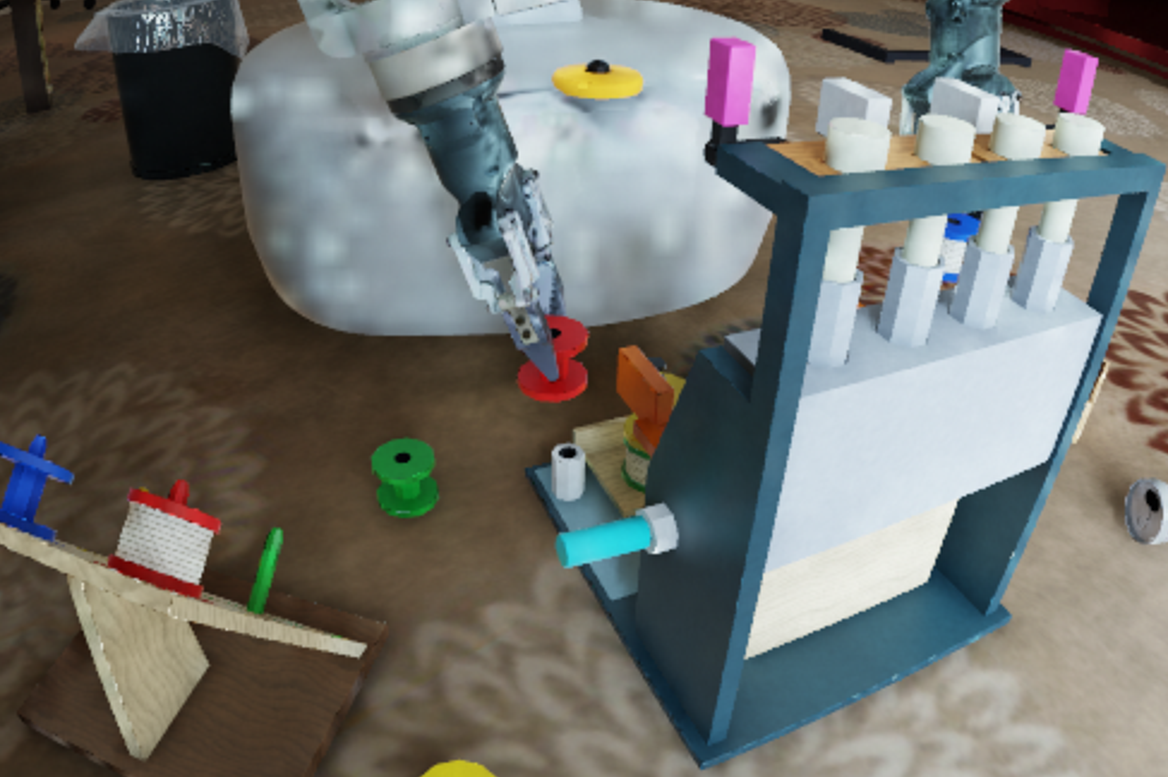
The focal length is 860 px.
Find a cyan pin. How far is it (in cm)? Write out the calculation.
Location: (634, 535)
Endpoints: (556, 552), (649, 529)
Size in pixels = √((649 − 556)² + (552 − 529)²) = 96 px
Real size ≈ 4.8 cm
Distance from the camera = focal length × real size / size in pixels = 860 × 4.8 / 96 = 43.0 cm
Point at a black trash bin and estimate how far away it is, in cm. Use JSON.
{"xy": [164, 109], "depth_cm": 108.5}
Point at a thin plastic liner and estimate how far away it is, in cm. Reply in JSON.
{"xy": [116, 34], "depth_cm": 100.7}
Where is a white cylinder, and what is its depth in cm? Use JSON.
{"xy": [850, 154], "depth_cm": 30.4}
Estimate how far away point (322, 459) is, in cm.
65.3
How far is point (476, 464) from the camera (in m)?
0.663
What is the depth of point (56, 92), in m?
1.638
